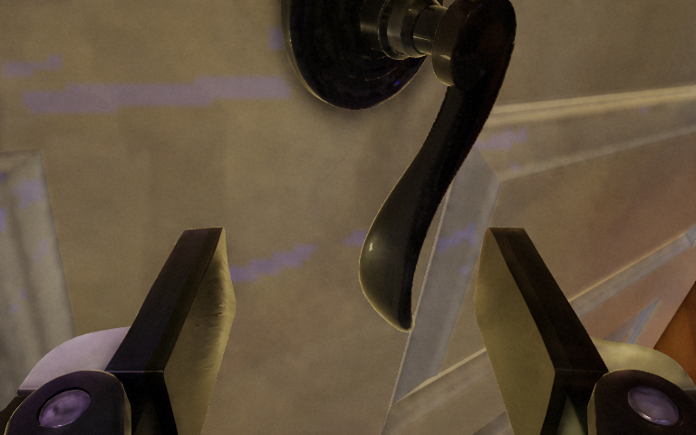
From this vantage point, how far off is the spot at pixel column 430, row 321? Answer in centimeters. About 31.9 cm.
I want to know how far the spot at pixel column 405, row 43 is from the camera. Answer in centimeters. 14.1 cm.
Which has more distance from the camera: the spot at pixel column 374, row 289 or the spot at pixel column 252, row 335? It's the spot at pixel column 252, row 335.
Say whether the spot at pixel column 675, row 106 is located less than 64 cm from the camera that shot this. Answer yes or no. Yes
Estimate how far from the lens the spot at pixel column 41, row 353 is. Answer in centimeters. Somewhere near 15.6 cm.
